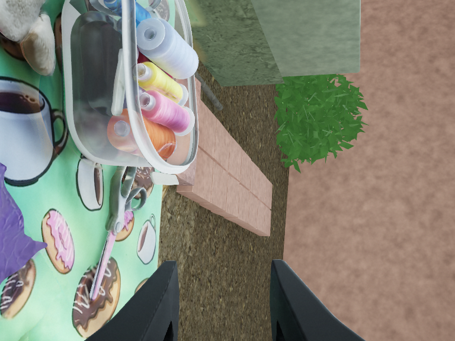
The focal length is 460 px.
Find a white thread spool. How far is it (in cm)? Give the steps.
Pixel: (159, 34)
Endpoints: (153, 62), (180, 35)
Span in the image = sqrt((180 - 153)^2 + (62 - 35)^2) = 38 px
Physical span: about 2.8 cm
Distance = focal length * physical span / span in the image = 460 * 2.8 / 38 = 33.9 cm
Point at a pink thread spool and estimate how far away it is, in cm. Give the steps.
Pixel: (181, 121)
Endpoints: (159, 123), (172, 100)
Span in the image = sqrt((172 - 159)^2 + (123 - 100)^2) = 26 px
Physical span: about 2.0 cm
Distance = focal length * physical span / span in the image = 460 * 2.0 / 26 = 35.4 cm
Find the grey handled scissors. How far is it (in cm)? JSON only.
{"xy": [119, 199], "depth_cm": 38.2}
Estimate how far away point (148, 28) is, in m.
0.328
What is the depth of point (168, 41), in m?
0.327
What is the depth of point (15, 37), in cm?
27.1
